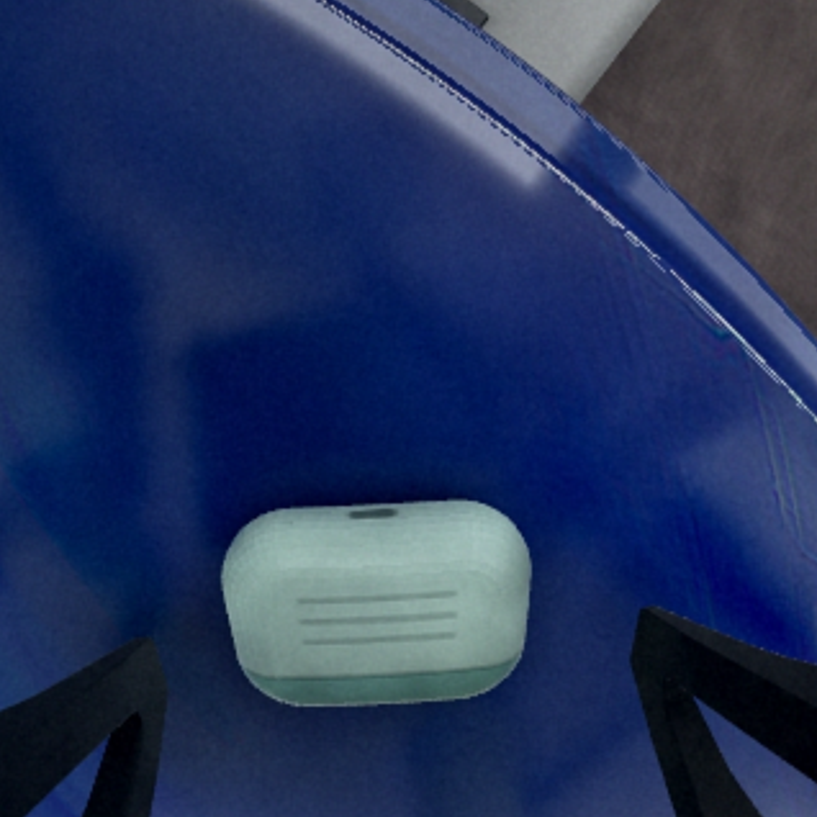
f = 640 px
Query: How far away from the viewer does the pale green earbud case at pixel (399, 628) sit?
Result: 11.4 cm.
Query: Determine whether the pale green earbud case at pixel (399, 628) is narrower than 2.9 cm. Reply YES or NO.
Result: NO.
